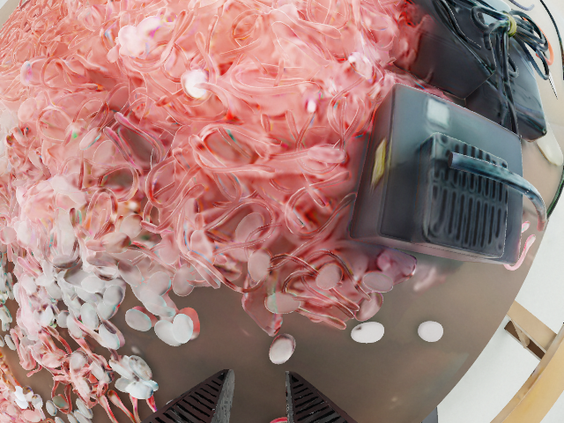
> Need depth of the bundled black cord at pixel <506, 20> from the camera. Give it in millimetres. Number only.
95
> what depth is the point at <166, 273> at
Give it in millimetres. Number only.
124
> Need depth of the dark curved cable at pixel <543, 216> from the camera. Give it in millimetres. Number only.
79
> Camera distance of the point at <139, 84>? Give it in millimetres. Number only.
107
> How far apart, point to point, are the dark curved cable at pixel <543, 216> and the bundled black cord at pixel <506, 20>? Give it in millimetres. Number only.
134
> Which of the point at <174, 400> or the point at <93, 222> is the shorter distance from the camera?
point at <174, 400>
